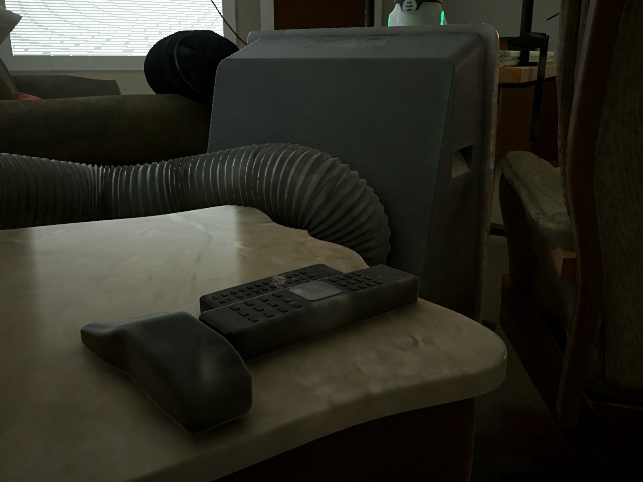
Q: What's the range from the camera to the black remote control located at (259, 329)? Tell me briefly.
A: It's about 0.393 m away.
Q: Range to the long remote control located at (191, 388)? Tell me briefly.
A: Maybe 0.303 m.
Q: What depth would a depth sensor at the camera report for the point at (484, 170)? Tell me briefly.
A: About 1.003 m from the camera.
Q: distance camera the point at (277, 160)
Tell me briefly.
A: It's about 0.834 m away.
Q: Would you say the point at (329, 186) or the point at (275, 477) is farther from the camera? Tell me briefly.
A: Farther: the point at (329, 186)
